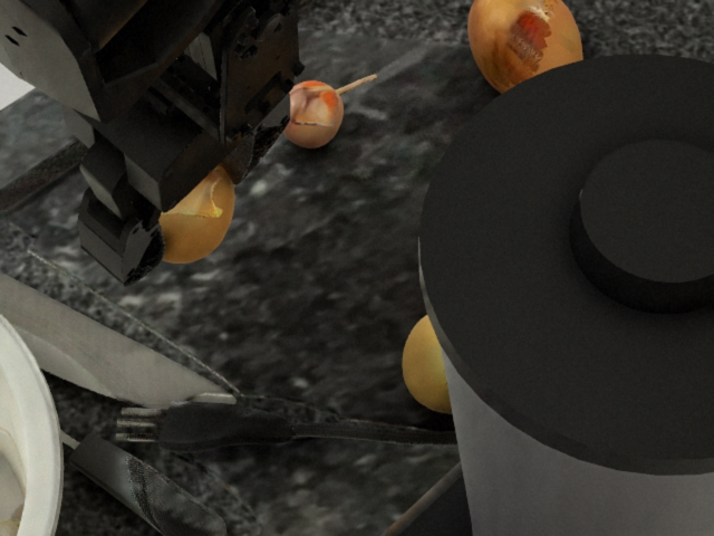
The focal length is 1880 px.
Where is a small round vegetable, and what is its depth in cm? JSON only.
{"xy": [311, 130], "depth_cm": 98.6}
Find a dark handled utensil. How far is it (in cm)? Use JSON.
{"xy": [169, 509], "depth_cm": 87.8}
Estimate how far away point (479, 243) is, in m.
0.543
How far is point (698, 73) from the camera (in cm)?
57.6
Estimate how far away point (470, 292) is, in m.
0.535
